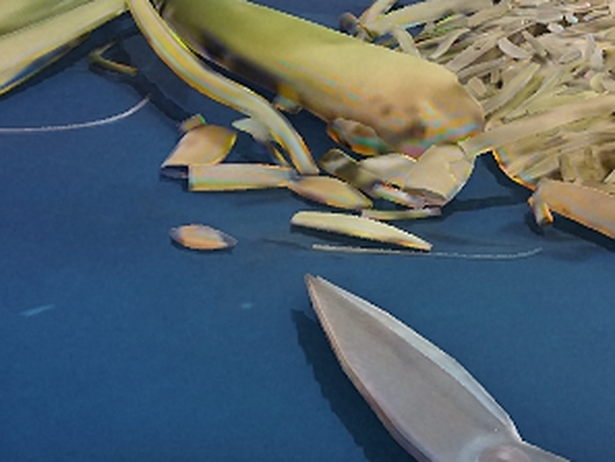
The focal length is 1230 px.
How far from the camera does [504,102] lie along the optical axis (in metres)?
0.410

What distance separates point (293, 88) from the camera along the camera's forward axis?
16.89 inches

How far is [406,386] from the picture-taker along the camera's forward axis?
27.1 cm

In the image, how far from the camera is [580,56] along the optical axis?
1.424 ft

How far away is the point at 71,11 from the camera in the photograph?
19.41 inches

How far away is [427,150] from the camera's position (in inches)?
15.04

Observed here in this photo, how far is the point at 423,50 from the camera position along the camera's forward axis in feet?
1.571

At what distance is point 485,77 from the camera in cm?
45.0

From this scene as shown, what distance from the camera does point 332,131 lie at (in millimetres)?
400
